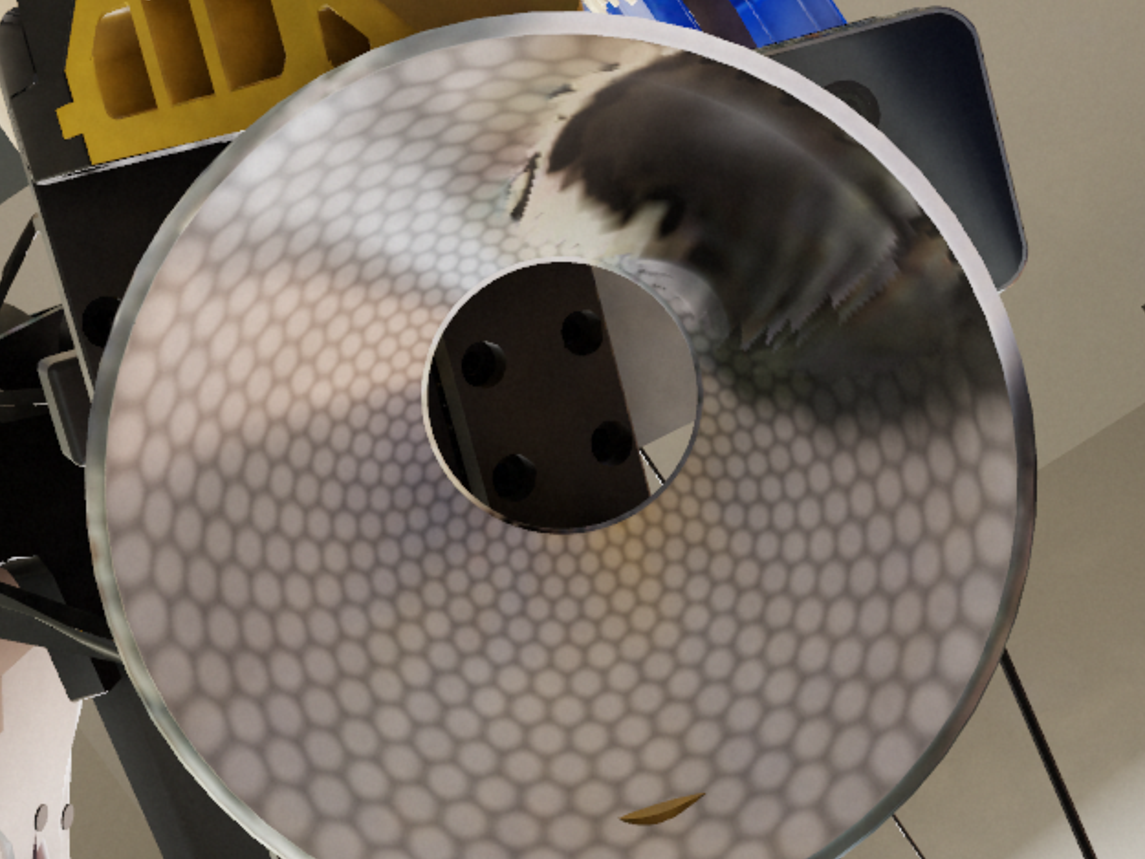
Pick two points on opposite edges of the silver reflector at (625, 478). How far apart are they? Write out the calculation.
Actual span: about 7.6 cm
Edge pixels: (84, 478), (1036, 478)
Apparent span = 1036 - 84 = 952 px
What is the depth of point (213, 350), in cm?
13.9
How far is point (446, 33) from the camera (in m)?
0.125
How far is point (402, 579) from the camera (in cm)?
16.2
